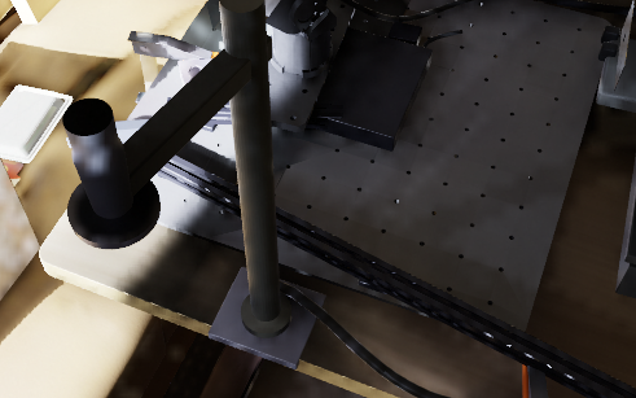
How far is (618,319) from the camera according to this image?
870 millimetres

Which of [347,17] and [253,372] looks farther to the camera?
[253,372]

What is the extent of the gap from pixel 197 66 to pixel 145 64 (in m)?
0.082

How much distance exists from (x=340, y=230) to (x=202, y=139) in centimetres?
18.7

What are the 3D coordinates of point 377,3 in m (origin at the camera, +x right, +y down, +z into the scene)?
(0.073, -0.239, 1.116)

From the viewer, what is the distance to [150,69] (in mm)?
1074

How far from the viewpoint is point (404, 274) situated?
850 millimetres

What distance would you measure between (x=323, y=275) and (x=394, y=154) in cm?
16.9

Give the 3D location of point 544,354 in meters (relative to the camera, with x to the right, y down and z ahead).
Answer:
(0.198, 0.136, 0.809)

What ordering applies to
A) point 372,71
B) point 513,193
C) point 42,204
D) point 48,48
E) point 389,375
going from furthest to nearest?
point 48,48, point 42,204, point 372,71, point 513,193, point 389,375

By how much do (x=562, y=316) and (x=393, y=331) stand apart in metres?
0.161

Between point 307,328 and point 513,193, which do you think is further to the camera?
point 513,193

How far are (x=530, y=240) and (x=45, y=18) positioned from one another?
96.5cm

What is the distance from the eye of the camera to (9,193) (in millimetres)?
1153

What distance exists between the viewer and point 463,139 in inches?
39.03

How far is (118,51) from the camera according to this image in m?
1.432

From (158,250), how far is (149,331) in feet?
1.138

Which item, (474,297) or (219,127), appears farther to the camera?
(219,127)

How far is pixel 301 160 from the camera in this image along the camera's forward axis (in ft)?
3.185

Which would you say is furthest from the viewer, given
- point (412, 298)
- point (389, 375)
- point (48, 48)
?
point (48, 48)

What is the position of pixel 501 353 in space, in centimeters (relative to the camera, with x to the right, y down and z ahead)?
(16.4, 13.7, 82.3)

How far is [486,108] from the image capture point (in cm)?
101.8

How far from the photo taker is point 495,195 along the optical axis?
3.110 ft
